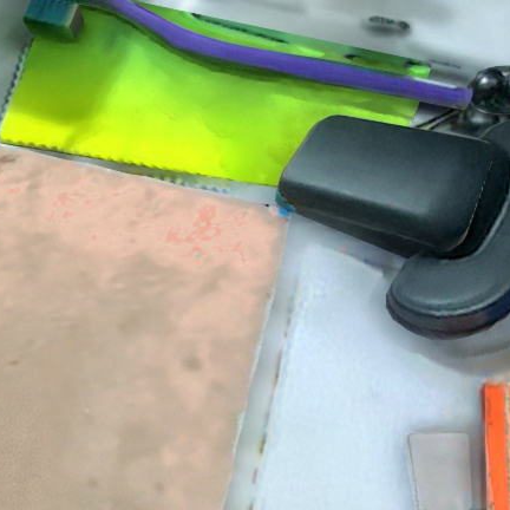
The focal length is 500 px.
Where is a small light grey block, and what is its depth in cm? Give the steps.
Pixel: (435, 472)
Endpoints: (408, 472), (470, 469)
Apparent size = sqrt((470 - 408)^2 + (472 - 469)^2) = 62 px
Physical size: about 1.9 cm
Depth = focal length * physical size / apparent size = 500 * 1.9 / 62 = 15.3 cm
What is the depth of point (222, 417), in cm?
16.6
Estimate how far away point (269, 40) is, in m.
0.206
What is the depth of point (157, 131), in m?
0.195
